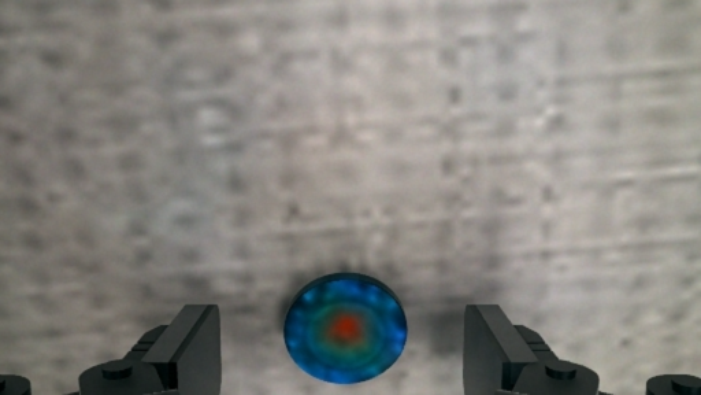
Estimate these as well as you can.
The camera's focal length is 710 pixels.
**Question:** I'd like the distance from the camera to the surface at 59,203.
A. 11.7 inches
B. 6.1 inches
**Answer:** B

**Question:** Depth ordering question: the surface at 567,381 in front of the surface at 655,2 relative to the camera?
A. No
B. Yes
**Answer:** B

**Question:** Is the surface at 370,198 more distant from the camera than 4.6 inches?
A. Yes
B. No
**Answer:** A

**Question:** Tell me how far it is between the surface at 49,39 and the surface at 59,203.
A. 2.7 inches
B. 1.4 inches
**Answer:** B

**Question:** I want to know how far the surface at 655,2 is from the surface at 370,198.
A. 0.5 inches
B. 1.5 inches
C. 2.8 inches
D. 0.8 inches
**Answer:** C

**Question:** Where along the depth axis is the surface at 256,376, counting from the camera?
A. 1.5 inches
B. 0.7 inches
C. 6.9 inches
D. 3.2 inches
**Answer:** C

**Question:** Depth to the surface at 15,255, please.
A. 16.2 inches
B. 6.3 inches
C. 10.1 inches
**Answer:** B

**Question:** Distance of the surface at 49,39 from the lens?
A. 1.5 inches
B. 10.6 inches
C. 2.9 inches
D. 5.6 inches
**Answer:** D

